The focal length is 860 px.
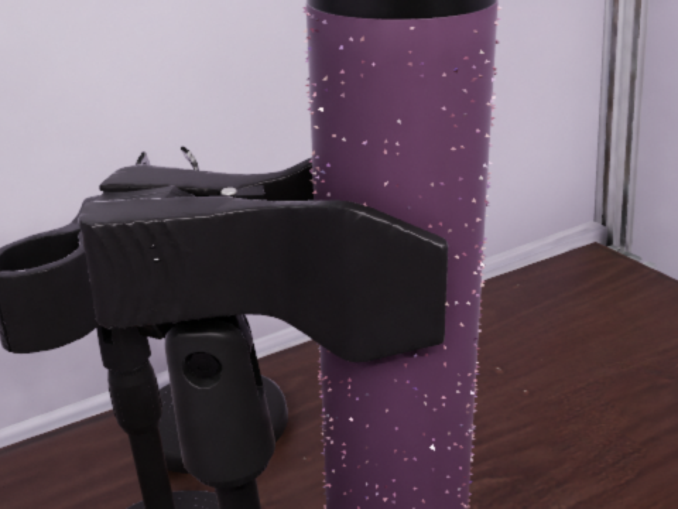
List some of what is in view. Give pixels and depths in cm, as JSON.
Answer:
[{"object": "black stand", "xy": [343, 296], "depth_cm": 17.6}]

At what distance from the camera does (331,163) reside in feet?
0.562

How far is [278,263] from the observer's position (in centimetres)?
18.4

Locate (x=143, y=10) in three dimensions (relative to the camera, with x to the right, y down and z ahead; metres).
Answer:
(-0.142, -0.176, 0.621)

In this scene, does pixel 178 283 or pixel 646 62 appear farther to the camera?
pixel 646 62

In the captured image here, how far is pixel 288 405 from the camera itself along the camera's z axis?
662 millimetres

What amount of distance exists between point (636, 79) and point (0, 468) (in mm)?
663

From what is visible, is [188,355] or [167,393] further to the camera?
[167,393]

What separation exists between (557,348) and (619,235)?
251mm

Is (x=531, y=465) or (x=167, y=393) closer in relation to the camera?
(x=531, y=465)

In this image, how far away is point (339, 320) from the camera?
0.588 feet

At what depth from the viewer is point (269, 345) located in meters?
0.754

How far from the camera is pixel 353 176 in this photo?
0.552ft

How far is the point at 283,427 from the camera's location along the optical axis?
2.057ft

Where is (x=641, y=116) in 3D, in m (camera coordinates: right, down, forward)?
(0.304, -0.138, 0.860)

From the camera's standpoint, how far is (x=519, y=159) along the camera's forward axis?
0.840 meters

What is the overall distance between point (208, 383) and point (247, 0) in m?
0.507

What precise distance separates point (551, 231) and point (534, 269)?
0.266ft
